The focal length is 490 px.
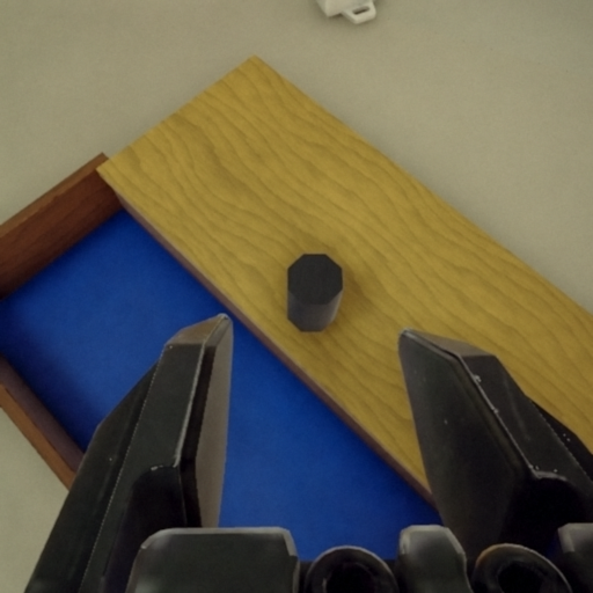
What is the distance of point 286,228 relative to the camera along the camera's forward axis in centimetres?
15.3

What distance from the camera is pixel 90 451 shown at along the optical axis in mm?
65

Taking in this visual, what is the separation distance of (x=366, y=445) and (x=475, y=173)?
12.2 cm

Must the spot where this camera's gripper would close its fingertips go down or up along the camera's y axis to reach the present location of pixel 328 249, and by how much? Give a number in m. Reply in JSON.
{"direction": "up", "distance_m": 0.024}

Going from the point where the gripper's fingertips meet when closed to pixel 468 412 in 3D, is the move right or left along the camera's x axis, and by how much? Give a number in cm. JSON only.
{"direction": "right", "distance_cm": 2.1}

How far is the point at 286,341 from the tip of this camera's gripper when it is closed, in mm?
31

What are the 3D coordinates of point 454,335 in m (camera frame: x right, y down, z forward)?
(0.046, 0.011, 0.142)

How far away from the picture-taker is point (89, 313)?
0.551 feet

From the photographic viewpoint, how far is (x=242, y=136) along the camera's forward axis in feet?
0.545

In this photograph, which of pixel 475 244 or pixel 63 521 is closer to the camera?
pixel 63 521

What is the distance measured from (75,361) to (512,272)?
143 mm

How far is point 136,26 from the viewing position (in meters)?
0.229

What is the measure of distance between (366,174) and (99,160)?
88 millimetres

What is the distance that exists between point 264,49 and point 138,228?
109 mm

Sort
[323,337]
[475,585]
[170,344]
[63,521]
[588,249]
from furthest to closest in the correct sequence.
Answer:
[588,249] → [323,337] → [170,344] → [63,521] → [475,585]

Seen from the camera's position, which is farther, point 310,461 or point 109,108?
point 109,108

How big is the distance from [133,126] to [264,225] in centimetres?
9.4

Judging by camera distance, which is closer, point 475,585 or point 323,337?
point 475,585

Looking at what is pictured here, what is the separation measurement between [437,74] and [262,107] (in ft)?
0.322

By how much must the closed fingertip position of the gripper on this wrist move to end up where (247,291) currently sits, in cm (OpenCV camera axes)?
(-1.8, -1.1, 3.5)

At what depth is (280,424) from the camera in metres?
0.156

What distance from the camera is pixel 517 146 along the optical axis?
0.209m

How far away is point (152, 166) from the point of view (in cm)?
16.1

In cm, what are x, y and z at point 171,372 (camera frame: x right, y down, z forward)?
(-1.8, 1.1, 7.1)

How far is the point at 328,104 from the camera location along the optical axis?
0.215 meters

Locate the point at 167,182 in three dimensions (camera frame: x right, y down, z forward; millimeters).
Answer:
(-42, -37, 159)

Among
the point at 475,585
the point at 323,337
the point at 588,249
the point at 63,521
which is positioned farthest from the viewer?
the point at 588,249
